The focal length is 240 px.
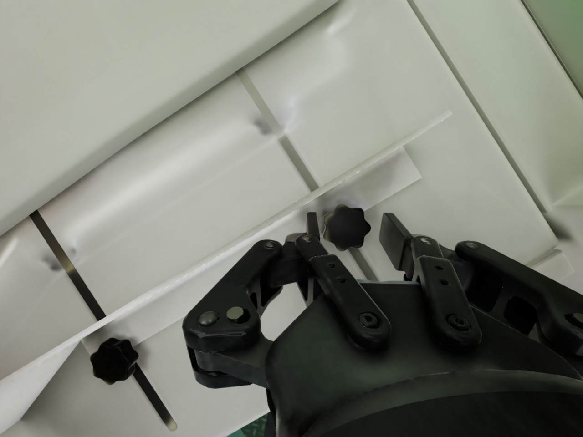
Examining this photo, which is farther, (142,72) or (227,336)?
(142,72)

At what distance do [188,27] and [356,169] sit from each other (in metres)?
0.155

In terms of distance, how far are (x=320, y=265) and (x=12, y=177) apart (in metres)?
0.235

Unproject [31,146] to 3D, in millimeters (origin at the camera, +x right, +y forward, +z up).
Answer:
(-187, 175, 52)

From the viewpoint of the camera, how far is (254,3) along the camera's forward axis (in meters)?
0.163

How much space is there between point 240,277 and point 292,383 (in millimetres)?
44

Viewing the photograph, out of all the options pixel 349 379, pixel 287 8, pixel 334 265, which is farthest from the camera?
pixel 287 8

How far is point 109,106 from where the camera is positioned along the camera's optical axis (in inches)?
6.70

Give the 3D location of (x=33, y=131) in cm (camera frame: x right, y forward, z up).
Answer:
(-18.5, 17.4, 6.3)

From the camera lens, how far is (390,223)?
148 mm

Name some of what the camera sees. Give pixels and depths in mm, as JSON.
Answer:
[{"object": "white side guide", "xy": [111, 342], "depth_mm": 183}]

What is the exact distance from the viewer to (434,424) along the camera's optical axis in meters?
0.032

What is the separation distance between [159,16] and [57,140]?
113mm

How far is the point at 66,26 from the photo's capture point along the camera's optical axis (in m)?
0.169

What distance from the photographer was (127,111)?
6.69 inches

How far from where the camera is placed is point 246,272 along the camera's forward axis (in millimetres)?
97

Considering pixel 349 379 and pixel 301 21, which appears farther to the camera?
pixel 301 21

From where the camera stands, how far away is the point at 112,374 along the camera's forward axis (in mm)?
180
